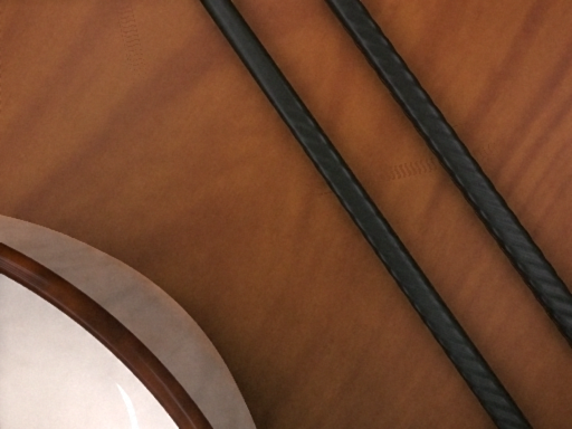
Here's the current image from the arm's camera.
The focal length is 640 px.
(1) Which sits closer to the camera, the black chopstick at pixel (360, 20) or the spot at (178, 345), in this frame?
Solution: That's the spot at (178, 345).
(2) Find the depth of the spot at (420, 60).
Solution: It's 13 cm away.
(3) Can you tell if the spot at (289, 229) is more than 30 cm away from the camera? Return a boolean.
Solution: False
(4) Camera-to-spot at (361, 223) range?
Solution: It's roughly 13 cm from the lens.
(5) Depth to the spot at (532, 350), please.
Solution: Depth: 13 cm.
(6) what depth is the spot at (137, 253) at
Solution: That's 14 cm.
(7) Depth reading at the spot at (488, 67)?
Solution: Close to 13 cm.
